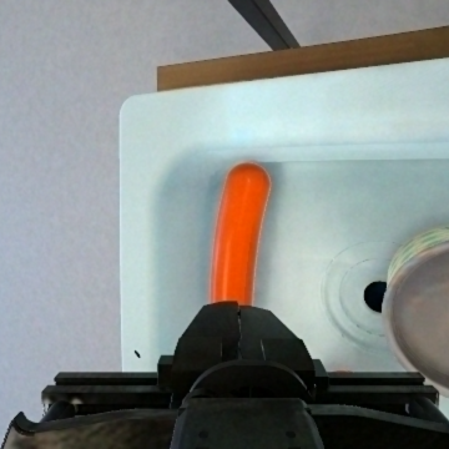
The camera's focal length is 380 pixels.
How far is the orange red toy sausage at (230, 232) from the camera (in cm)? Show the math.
True size ≈ 2.5 cm
Endpoints: (214, 230), (259, 237)
Apparent size = √((259 - 214)² + (237 - 230)²) = 46 px
Depth = focal length · true size / apparent size = 380 · 2.5 / 46 = 20.7 cm
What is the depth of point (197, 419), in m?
0.073
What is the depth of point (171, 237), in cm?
20.6
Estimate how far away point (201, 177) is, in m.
0.218
